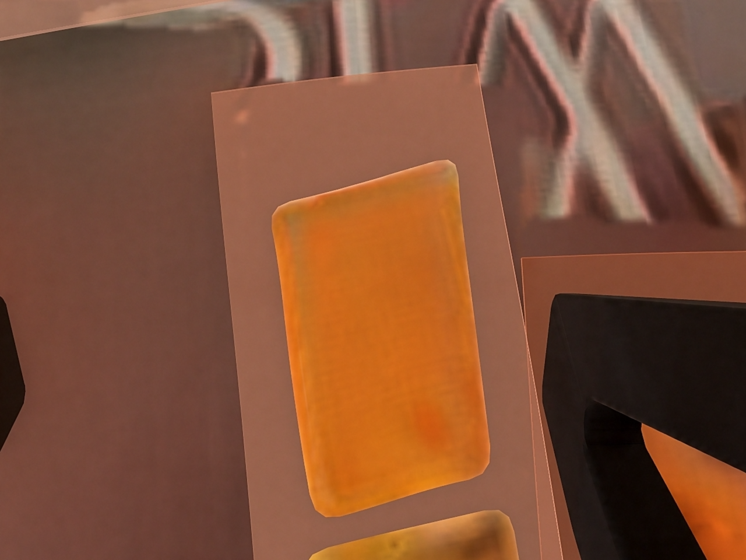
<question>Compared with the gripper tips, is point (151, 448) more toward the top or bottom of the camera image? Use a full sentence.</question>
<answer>Point (151, 448) is closer to the bottom edge than the gripper tips.</answer>
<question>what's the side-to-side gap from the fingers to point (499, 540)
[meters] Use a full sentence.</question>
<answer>I need to move sideways to line up with point (499, 540), and the move is 0.034 meters to the right.</answer>
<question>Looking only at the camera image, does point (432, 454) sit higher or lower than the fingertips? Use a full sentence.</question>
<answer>In the camera image, point (432, 454) appears lower than the fingertips.</answer>
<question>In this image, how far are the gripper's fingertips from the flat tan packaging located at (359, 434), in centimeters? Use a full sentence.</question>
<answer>The distance from the fingertips to the flat tan packaging located at (359, 434) is 4.4 centimeters.</answer>
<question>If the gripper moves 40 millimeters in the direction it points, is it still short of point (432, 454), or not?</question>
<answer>no</answer>
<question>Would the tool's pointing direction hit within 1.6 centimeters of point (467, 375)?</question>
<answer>no</answer>
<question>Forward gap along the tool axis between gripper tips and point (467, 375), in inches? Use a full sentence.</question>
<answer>The remaining forward travel before the fingers are even with point (467, 375) is 1.5 inches.</answer>
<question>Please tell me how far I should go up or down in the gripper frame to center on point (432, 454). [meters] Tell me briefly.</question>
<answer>The gripper should go 0.036 meters down.</answer>
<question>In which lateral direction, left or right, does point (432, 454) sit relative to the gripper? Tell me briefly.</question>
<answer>To center on point (432, 454), the arm must translate right.</answer>
